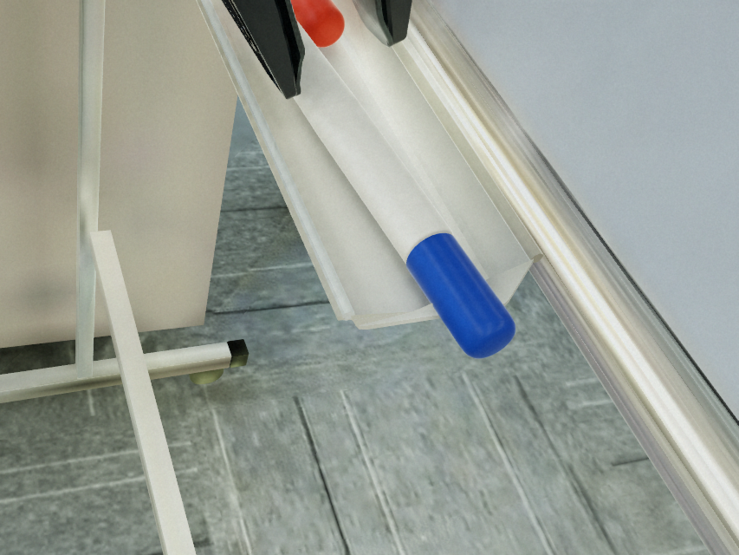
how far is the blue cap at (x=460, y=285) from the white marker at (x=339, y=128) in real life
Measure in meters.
Around 0.045 meters.
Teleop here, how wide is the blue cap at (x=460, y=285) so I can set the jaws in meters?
Around 0.011 meters.
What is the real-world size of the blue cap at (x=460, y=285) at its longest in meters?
Around 0.024 meters.
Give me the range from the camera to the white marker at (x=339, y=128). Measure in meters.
Around 0.174 meters.
